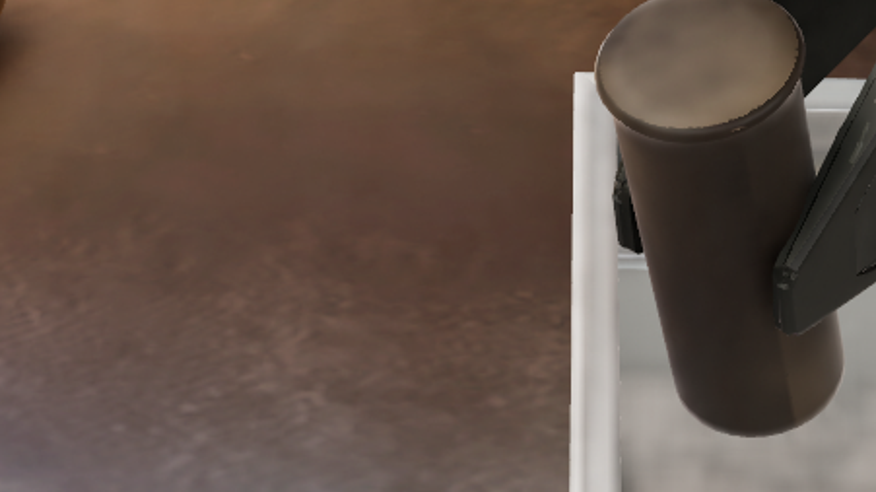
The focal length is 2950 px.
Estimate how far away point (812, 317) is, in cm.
37.7
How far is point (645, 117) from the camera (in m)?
0.35
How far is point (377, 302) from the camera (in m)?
0.57
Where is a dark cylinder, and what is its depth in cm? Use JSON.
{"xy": [717, 253], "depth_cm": 36.9}
